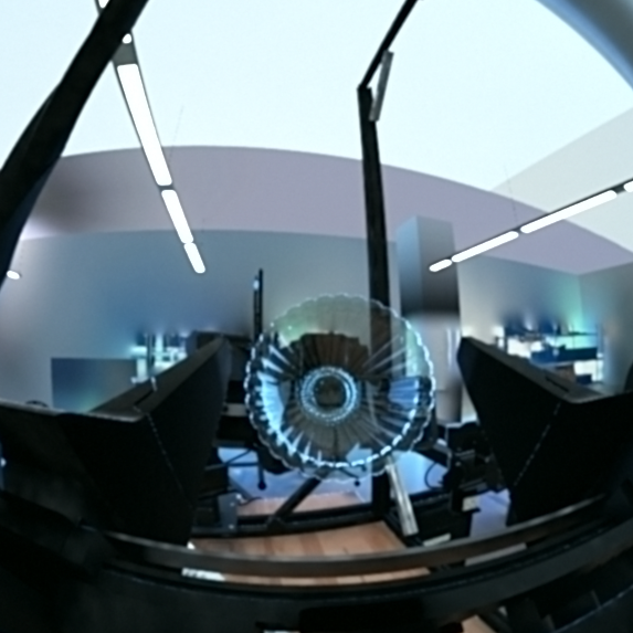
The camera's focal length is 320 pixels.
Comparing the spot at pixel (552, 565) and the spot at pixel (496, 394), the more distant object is the spot at pixel (496, 394).
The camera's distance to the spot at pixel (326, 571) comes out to 1.7 in.
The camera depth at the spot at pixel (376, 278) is 25.8 in.
